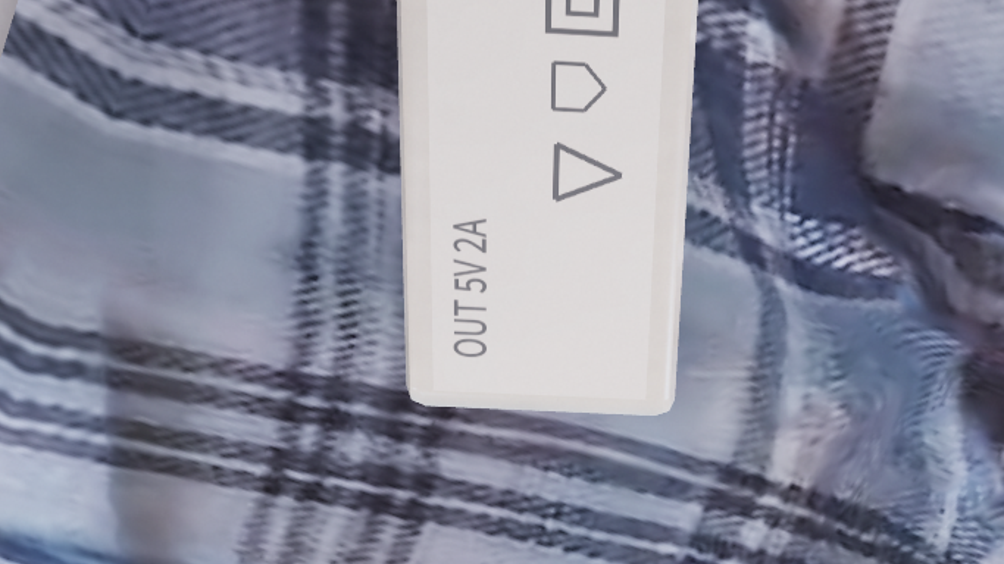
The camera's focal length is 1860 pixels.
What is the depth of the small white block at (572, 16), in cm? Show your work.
Actual size ~ 2.3 cm
Edge pixels: (396, 16), (696, 16)
Apparent size = 696 - 396 = 300 px
Depth = focal length * actual size / apparent size = 1860 * 2.3 / 300 = 14.3 cm
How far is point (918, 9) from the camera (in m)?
0.190
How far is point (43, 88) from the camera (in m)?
0.192
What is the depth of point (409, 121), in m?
0.146
